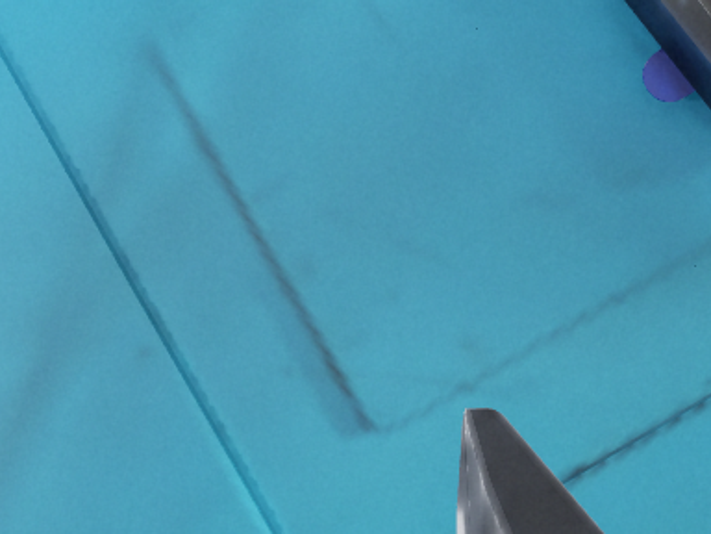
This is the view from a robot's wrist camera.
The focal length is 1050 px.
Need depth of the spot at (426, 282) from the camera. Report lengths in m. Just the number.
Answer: 0.158
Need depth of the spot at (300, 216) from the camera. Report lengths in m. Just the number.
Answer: 0.160
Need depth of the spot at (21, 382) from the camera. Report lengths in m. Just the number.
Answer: 0.158
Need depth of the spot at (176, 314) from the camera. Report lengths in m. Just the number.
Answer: 0.159
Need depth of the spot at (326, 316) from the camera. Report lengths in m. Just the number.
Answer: 0.158
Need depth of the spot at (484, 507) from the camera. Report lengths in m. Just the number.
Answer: 0.075
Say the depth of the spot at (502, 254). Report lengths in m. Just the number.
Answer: 0.158
